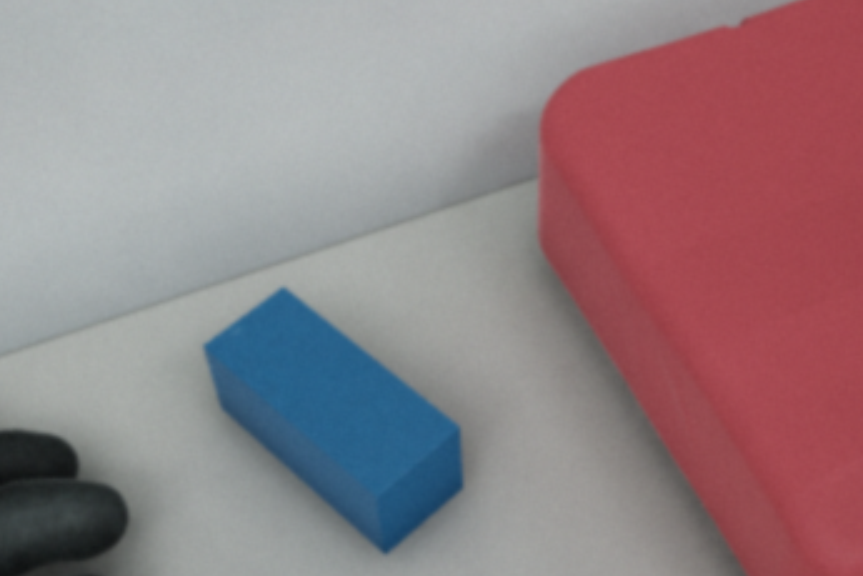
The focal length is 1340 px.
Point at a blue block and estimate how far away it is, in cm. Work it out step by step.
Pixel: (331, 399)
Edges: (234, 323), (440, 506)
Span in the image = √((440 − 234)² + (506 − 323)²) = 276 px
Physical span ≈ 9.0 cm
Distance from the camera = focal length × physical span ÷ span in the image = 1340 × 9.0 ÷ 276 = 43.7 cm
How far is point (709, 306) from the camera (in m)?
0.388
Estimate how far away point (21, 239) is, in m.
0.455
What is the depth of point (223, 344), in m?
0.436
